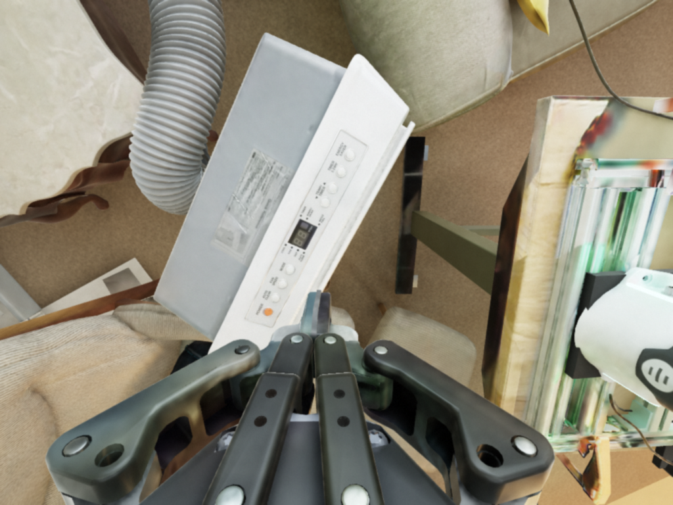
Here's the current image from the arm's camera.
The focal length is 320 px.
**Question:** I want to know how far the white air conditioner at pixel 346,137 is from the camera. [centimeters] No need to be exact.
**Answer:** Looks like 43 centimeters.

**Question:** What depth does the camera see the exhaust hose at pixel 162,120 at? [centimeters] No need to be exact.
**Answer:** That's 56 centimeters.

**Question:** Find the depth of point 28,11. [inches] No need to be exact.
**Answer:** Looks like 22 inches.

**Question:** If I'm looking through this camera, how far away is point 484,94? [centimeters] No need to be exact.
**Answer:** I'd say 56 centimeters.

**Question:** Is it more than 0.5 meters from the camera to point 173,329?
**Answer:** yes

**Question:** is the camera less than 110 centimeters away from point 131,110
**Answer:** yes

